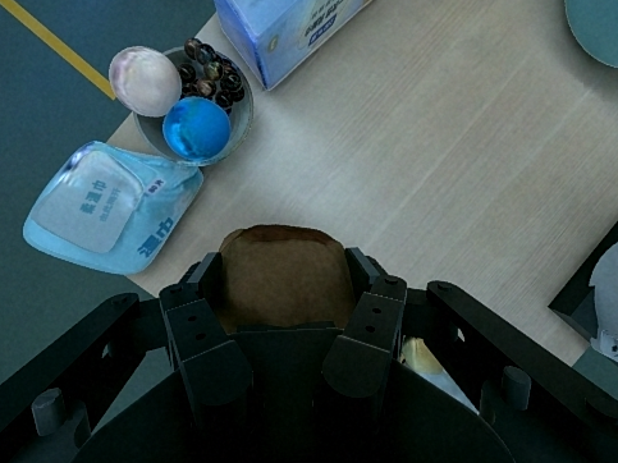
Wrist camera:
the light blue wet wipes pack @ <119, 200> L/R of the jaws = Left
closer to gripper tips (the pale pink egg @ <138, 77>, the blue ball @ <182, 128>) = The blue ball
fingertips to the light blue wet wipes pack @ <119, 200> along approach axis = 0.13 m
